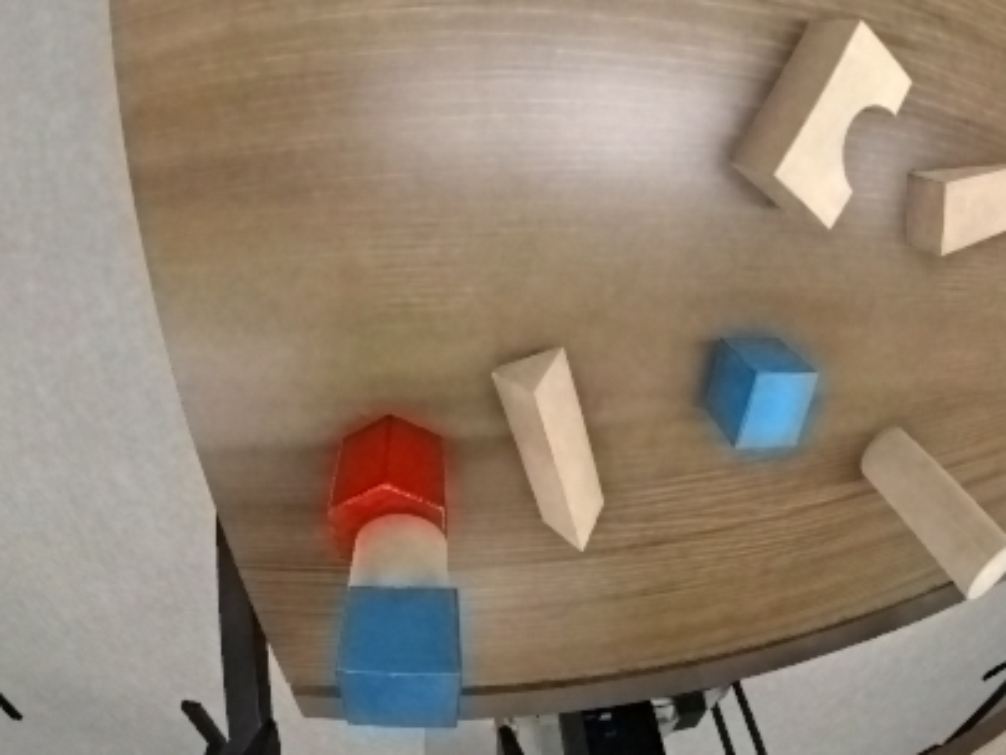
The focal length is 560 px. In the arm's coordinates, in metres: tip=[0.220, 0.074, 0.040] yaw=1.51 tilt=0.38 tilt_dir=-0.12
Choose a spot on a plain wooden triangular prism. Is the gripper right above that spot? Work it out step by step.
Plain wooden triangular prism: pixel (545, 391)
Spot straight below the gripper: (388, 721)
Error right in the picture ≈ 0.047 m
Error up in the picture ≈ 0.057 m
Picture right, in the arm's axes = (cos(yaw), sin(yaw)) = (cos(1.51), sin(1.51)) = (0.061, 0.998)
Picture up, in the arm's axes = (-sin(yaw), cos(yaw)) = (-0.998, 0.061)
Move = error right × picture right + error up × picture up = 0.047 × (0.061, 0.998) + 0.057 × (-0.998, 0.061) = (-0.054, 0.050) m
Target = tip + move = (0.220, 0.074) + (-0.054, 0.050) = (0.166, 0.124) m
Distance to move = √((-0.054)² + 0.050²) = 0.074 m
Lined up (within 0.02 m)? 0.074 ≥ 0.02, so no
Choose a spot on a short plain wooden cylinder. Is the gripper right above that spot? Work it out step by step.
Short plain wooden cylinder: pixel (418, 547)
Spot straight below the gripper: (388, 721)
Error right in the picture ≈ 0.008 m
Error up in the picture ≈ 0.025 m
Picture right, in the arm's axes = (cos(yaw), sin(yaw)) = (cos(1.51), sin(1.51)) = (0.061, 0.998)
Picture up, in the arm's axes = (-sin(yaw), cos(yaw)) = (-0.998, 0.061)
Move = error right × picture right + error up × picture up = 0.008 × (0.061, 0.998) + 0.025 × (-0.998, 0.061) = (-0.024, 0.010) m
Target = tip + move = (0.220, 0.074) + (-0.024, 0.010) = (0.196, 0.084) m
Distance to move = √((-0.024)² + 0.010²) = 0.026 m
Lined up (within 0.02 m)? 0.026 ≥ 0.02, so no
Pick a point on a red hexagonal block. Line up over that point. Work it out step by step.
Red hexagonal block: pixel (381, 485)
Spot straight below the gripper: (388, 721)
Error right in the picture ≈ -0.004 m
Error up in the picture ≈ 0.036 m
Picture right, in the arm's axes = (cos(yaw), sin(yaw)) = (cos(1.51), sin(1.51)) = (0.061, 0.998)
Picture up, in the arm's axes = (-sin(yaw), cos(yaw)) = (-0.998, 0.061)
Move = error right × picture right + error up × picture up = -0.004 × (0.061, 0.998) + 0.036 × (-0.998, 0.061) = (-0.036, -0.002) m
Target = tip + move = (0.220, 0.074) + (-0.036, -0.002) = (0.184, 0.072) m
Distance to move = √((-0.036)² + (-0.002)²) = 0.036 m
Lined up to begin with (within 0.02 m)? 0.036 ≥ 0.02, so no
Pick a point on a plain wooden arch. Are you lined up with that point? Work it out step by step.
Plain wooden arch: pixel (783, 140)
Spot straight below the gripper: (388, 721)
Error right in the picture ≈ 0.113 m
Error up in the picture ≈ 0.142 m
Picture right, in the arm's axes = (cos(yaw), sin(yaw)) = (cos(1.51), sin(1.51)) = (0.061, 0.998)
Picture up, in the arm's axes = (-sin(yaw), cos(yaw)) = (-0.998, 0.061)
Move = error right × picture right + error up × picture up = 0.113 × (0.061, 0.998) + 0.142 × (-0.998, 0.061) = (-0.135, 0.121) m
Target = tip + move = (0.220, 0.074) + (-0.135, 0.121) = (0.085, 0.195) m
Distance to move = √((-0.135)² + 0.121²) = 0.181 m
Lined up (within 0.02 m)? 0.181 ≥ 0.02, so no
